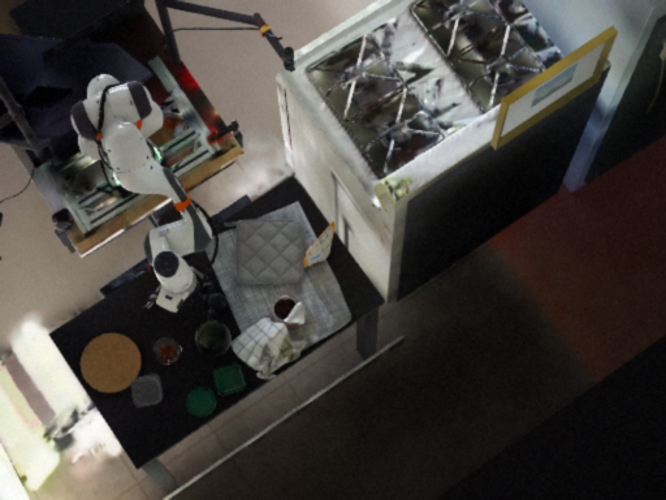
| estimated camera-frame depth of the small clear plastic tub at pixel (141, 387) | 14.2 ft. |
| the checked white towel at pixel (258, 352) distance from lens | 14.2 ft. |
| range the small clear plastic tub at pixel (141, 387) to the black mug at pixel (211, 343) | 0.8 ft. |
